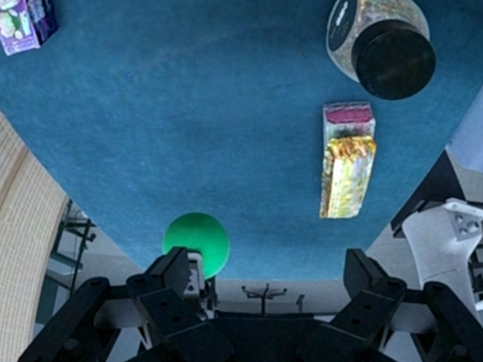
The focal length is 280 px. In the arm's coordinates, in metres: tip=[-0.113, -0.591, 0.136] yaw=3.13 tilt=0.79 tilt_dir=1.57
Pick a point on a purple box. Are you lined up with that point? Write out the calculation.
Purple box: pixel (33, 20)
Going straight down, the gripper lands at: (267, 52)
Offset right in the picture ≈ -0.226 m
Offset up in the picture ≈ 0.101 m
Picture right, in the arm's axes = (cos(yaw), sin(yaw)) = (cos(3.13), sin(3.13)) = (-1.000, 0.012)
Picture up, in the arm's axes = (-sin(yaw), cos(yaw)) = (-0.012, -1.000)
Move = offset right × picture right + offset up × picture up = -0.226 × (-1.000, 0.012) + 0.101 × (-0.012, -1.000) = (0.225, -0.104) m
Target = tip + move = (-0.113, -0.591) + (0.225, -0.104) = (0.112, -0.695) m
Length of the move = √(0.225² + (-0.104)²) = 0.248 m
Lined up (within 0.02 m)? 0.248 ≥ 0.02, so no
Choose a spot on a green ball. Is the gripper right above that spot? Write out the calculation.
Green ball: pixel (188, 229)
Going straight down, the gripper lands at: (267, 52)
Offset right in the picture ≈ -0.066 m
Offset up in the picture ≈ -0.062 m
Picture right, in the arm's axes = (cos(yaw), sin(yaw)) = (cos(3.13), sin(3.13)) = (-1.000, 0.012)
Picture up, in the arm's axes = (-sin(yaw), cos(yaw)) = (-0.012, -1.000)
Move = offset right × picture right + offset up × picture up = -0.066 × (-1.000, 0.012) + (-0.062) × (-0.012, -1.000) = (0.067, 0.061) m
Target = tip + move = (-0.113, -0.591) + (0.067, 0.061) = (-0.046, -0.530) m
Length of the move = √(0.067² + 0.061²) = 0.091 m
Lined up (within 0.02 m)? 0.091 ≥ 0.02, so no
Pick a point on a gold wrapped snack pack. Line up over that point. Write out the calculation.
Gold wrapped snack pack: pixel (349, 170)
Going straight down, the gripper lands at: (267, 52)
Offset right in the picture ≈ 0.102 m
Offset up in the picture ≈ -0.119 m
Picture right, in the arm's axes = (cos(yaw), sin(yaw)) = (cos(3.13), sin(3.13)) = (-1.000, 0.012)
Picture up, in the arm's axes = (-sin(yaw), cos(yaw)) = (-0.012, -1.000)
Move = offset right × picture right + offset up × picture up = 0.102 × (-1.000, 0.012) + (-0.119) × (-0.012, -1.000) = (-0.101, 0.120) m
Target = tip + move = (-0.113, -0.591) + (-0.101, 0.120) = (-0.214, -0.471) m
Length of the move = √((-0.101)² + 0.120²) = 0.157 m
Lined up to begin with (within 0.02 m)? 0.157 ≥ 0.02, so no
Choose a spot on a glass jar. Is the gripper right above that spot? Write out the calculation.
Glass jar: pixel (387, 4)
Going straight down, the gripper lands at: (267, 52)
Offset right in the picture ≈ 0.088 m
Offset up in the picture ≈ 0.089 m
Picture right, in the arm's axes = (cos(yaw), sin(yaw)) = (cos(3.13), sin(3.13)) = (-1.000, 0.012)
Picture up, in the arm's axes = (-sin(yaw), cos(yaw)) = (-0.012, -1.000)
Move = offset right × picture right + offset up × picture up = 0.088 × (-1.000, 0.012) + 0.089 × (-0.012, -1.000) = (-0.089, -0.088) m
Target = tip + move = (-0.113, -0.591) + (-0.089, -0.088) = (-0.202, -0.679) m
Length of the move = √((-0.089)² + (-0.088)²) = 0.125 m
Lined up (within 0.02 m)? 0.125 ≥ 0.02, so no
